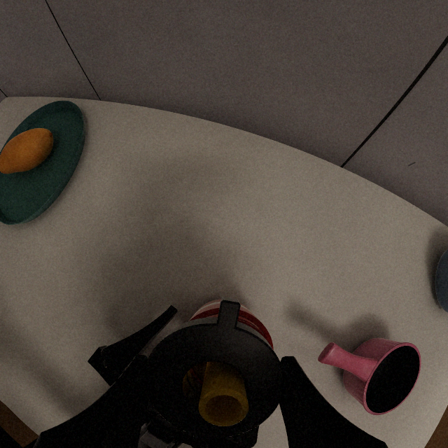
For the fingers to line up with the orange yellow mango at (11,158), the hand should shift 303 mm to the left.
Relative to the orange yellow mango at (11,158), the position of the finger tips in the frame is lower.
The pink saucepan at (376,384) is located 254 mm from the end effector's fingertips.
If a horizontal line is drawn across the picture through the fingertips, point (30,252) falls above it.
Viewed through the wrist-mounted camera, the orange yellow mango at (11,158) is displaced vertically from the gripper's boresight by 131 mm up.
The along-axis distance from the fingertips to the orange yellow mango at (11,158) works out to 156 mm.
